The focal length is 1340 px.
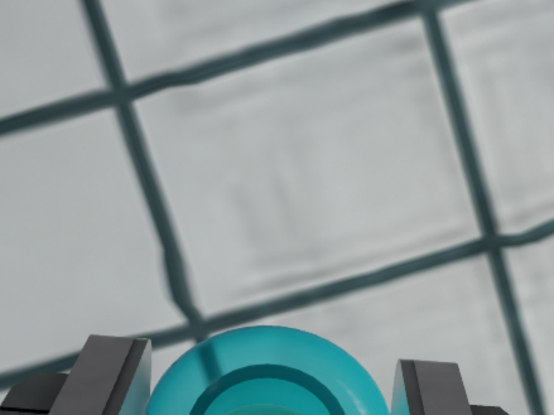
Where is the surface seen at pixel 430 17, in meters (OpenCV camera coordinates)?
(0.022, -0.028, 0.195)

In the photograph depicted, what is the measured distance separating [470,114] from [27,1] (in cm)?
6.7

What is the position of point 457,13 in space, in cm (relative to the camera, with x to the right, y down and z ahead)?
(2.6, -2.8, 19.5)

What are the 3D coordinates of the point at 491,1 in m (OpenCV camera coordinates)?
(0.031, -0.030, 0.195)

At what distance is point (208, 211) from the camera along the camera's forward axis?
204 mm

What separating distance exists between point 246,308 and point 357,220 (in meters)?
0.02

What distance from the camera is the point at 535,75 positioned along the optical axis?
19.7 cm

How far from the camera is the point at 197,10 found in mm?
197

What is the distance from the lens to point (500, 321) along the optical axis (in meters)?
0.21

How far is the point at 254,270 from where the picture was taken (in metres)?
0.21

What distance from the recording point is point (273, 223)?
20.4cm

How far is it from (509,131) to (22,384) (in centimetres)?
8.7

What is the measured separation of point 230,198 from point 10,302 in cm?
3.8

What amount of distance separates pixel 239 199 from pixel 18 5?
0.140ft

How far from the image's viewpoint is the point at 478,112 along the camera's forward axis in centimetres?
19.9

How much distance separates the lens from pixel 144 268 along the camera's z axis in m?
0.21

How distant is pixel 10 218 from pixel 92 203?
1.3 cm

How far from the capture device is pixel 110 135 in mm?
202
